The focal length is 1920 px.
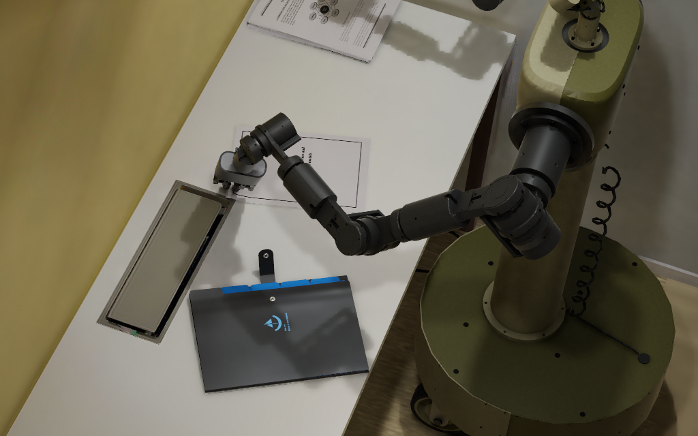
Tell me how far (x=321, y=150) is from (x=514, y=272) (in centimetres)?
50.3

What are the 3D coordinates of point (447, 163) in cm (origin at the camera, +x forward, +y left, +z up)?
(421.6, -21.6, 11.9)

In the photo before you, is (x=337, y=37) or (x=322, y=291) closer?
(x=322, y=291)

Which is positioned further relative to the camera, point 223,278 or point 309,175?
point 223,278

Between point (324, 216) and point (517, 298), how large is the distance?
29.27 inches

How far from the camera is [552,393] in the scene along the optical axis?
4303 millimetres

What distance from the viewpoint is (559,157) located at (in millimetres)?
3602

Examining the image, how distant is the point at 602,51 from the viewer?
3.677 metres

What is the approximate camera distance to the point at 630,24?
3725mm

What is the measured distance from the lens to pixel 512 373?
4329 millimetres

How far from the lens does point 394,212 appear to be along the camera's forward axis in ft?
11.999

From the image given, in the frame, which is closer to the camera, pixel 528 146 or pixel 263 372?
pixel 528 146

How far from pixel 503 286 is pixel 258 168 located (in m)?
0.699

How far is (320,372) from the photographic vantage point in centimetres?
385.3

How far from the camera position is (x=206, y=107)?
427.2 cm

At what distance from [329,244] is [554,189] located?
2.127 feet

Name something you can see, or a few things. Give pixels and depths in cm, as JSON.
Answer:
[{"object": "dark grey folder", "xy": [310, 329], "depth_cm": 391.3}, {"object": "grey cable port lid", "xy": [169, 253], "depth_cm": 402.2}]

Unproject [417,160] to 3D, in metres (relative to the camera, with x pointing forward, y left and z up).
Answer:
(4.217, -0.150, 0.126)
